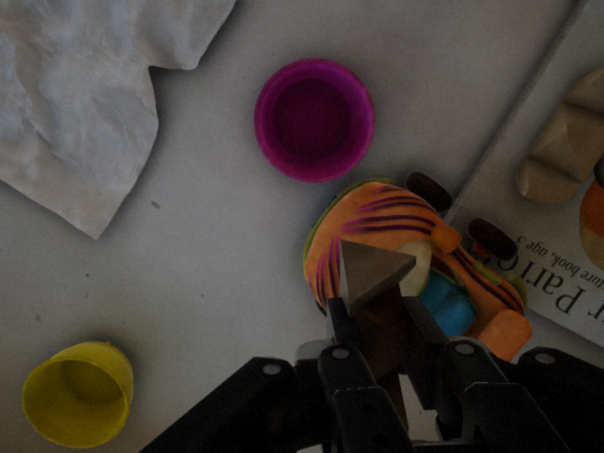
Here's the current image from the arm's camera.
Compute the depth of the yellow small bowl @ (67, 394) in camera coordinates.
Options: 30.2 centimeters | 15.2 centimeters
30.2 centimeters
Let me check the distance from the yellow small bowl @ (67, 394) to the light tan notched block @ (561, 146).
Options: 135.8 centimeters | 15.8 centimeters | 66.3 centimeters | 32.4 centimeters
32.4 centimeters
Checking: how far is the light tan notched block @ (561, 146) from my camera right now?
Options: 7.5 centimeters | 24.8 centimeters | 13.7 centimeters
24.8 centimeters
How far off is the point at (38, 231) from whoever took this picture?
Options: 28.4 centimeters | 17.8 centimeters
28.4 centimeters
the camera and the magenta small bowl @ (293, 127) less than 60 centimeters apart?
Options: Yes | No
Yes
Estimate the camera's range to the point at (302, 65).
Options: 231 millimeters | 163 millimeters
231 millimeters
